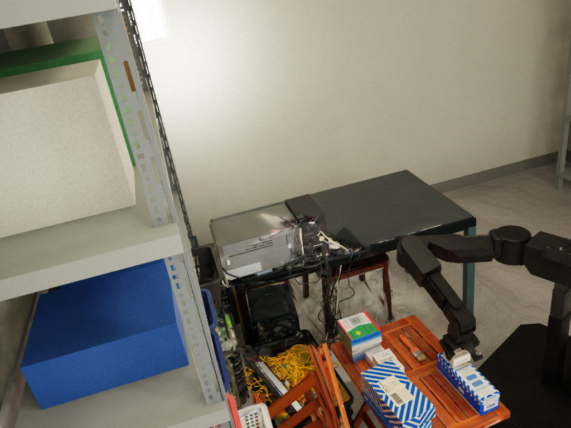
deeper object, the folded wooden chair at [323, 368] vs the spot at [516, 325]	the spot at [516, 325]
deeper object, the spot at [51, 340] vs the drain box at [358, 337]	the drain box at [358, 337]
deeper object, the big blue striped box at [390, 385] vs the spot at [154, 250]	the big blue striped box at [390, 385]
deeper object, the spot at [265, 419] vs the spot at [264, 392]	the spot at [264, 392]
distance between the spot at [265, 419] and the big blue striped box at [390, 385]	0.4 m
